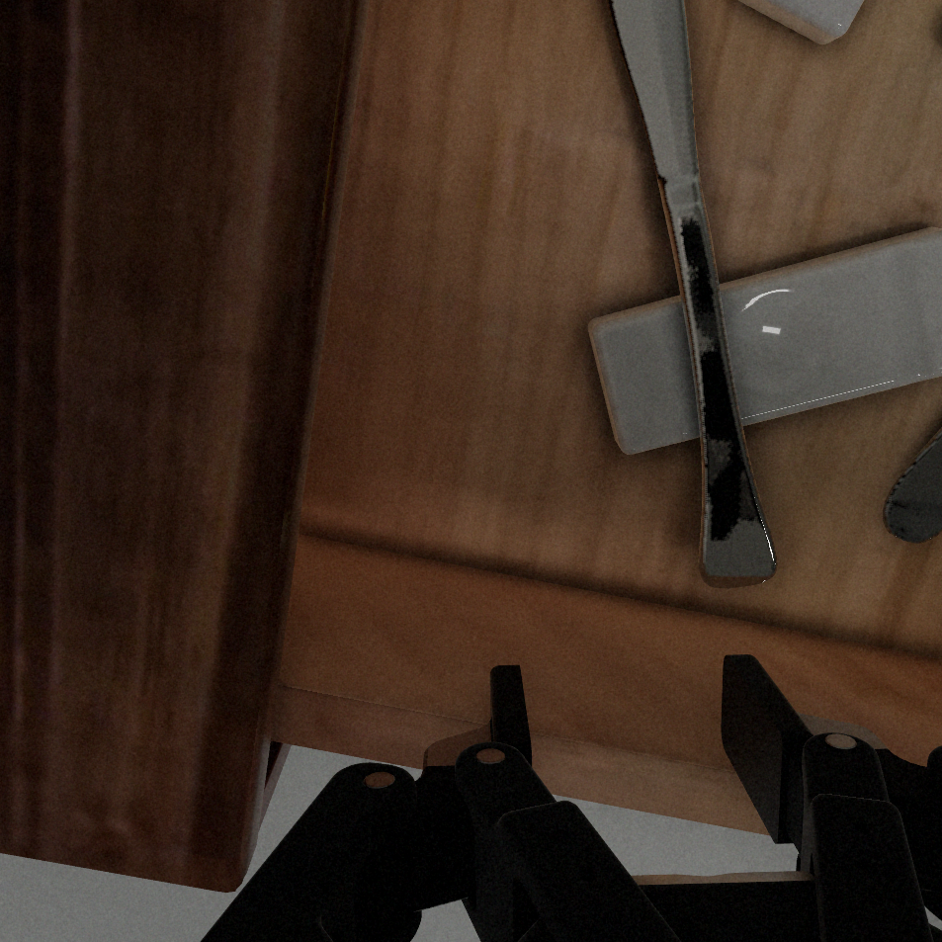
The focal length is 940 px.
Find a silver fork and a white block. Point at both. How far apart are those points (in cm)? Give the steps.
Silver fork: at (916, 510), depth ≈ 28.1 cm
White block: at (840, 301), depth ≈ 25.2 cm
Gap in the image plane ≈ 6.7 cm
Depth gap = 28.1 - 25.2 = 2.9 cm
Total distance = √(gap in the image plane² + depth gap²) = √(6.7² + 2.9²) = 7.3 cm
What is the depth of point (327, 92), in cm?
15.8
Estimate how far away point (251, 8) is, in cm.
15.4
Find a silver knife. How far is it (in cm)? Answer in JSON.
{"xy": [650, 64], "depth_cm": 24.1}
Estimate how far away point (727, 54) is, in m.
0.248
